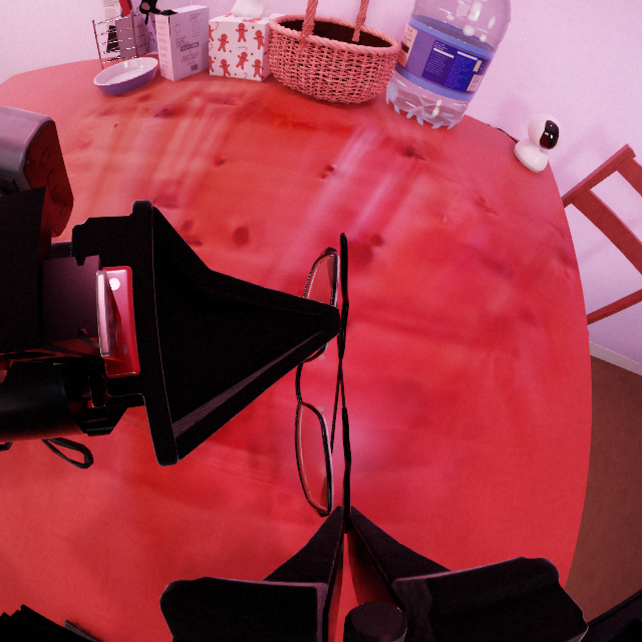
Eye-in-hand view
| camera range to the round dish at (123, 82) | 419 mm |
| the white carton at (192, 34) distance to camera | 413 mm |
| the white carton at (192, 34)–the gingerbread man tissue box at (240, 54) distance | 111 mm |
| camera depth of the wire rack at (130, 34) | 443 mm |
| line length point (256, 58) to the wicker basket at (298, 46) | 107 mm |
